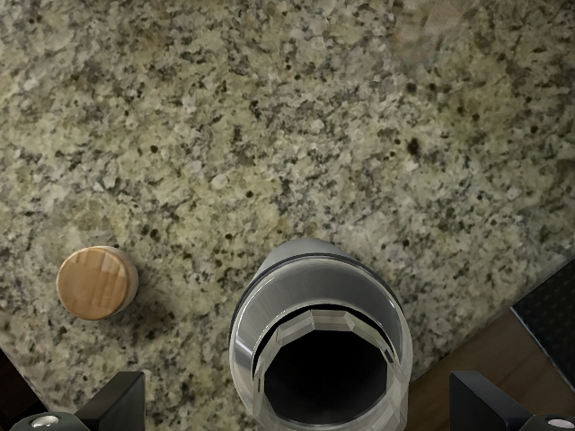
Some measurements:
Q1. closest to fingertips? the dark grey bottle seen at (318, 338) / point (78, 282)
Format: JSON
A1. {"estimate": "dark grey bottle seen at (318, 338)"}

Q2. TCP to point (555, 59), side/vertical/depth components? In meters, please. Format: JSON Positive means right and down and forward.
A2. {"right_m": 0.187, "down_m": -0.166, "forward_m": 0.214}

Q3. how far to point (534, 202) from the fingertips
In meters, please. Format: JSON
A3. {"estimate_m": 0.282}

